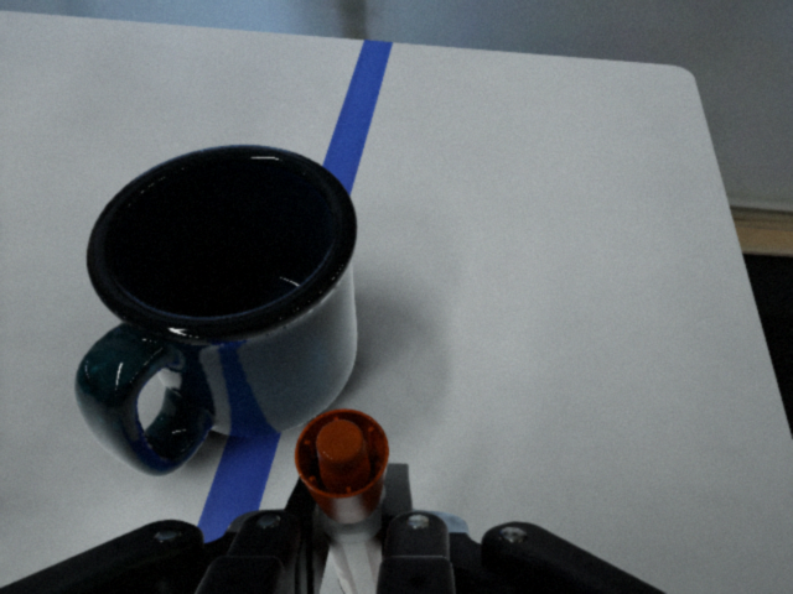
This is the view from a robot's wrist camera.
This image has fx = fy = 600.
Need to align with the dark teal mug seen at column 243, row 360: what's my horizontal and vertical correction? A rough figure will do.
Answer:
5 centimeters left; 3 centimeters up.
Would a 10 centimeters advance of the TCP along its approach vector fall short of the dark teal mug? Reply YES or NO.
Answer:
NO.
